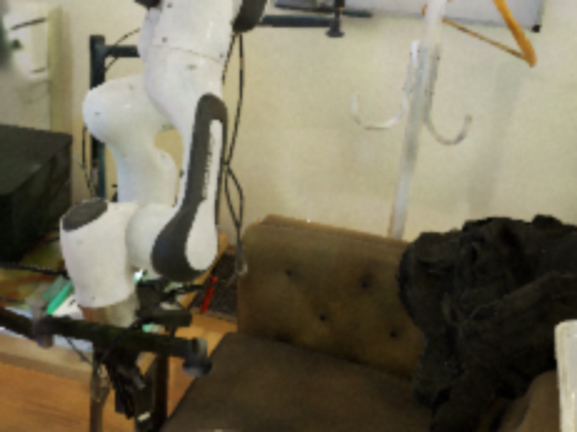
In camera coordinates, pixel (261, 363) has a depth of 2.18 m.
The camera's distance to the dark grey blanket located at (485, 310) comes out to 1.93 m.
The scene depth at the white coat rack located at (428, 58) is 2.19 m.
